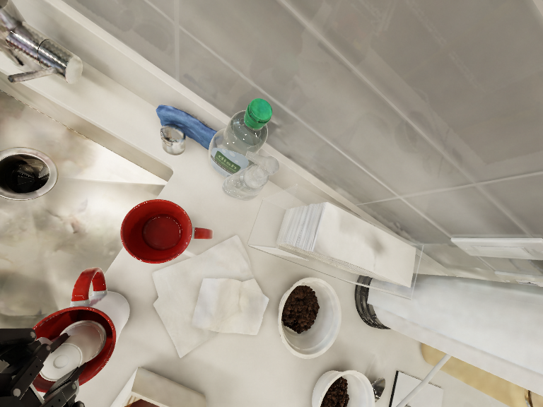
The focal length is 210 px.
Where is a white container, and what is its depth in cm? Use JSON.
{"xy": [324, 328], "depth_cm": 46.3}
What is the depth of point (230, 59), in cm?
26.2
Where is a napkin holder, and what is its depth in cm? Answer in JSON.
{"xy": [269, 228], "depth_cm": 38.0}
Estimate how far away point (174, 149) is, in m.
0.398
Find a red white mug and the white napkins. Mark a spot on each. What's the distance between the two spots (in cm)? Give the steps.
Red white mug: at (165, 229), depth ≈ 39.4 cm
White napkins: at (187, 307), depth ≈ 39.4 cm
Gap in the image plane ≈ 14.9 cm
Depth gap = 39.4 - 39.4 = 0.0 cm
Total distance = sqrt(gap in the image plane^2 + depth gap^2) = sqrt(14.9^2 + 0.0^2) = 14.9 cm
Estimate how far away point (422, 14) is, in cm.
15.5
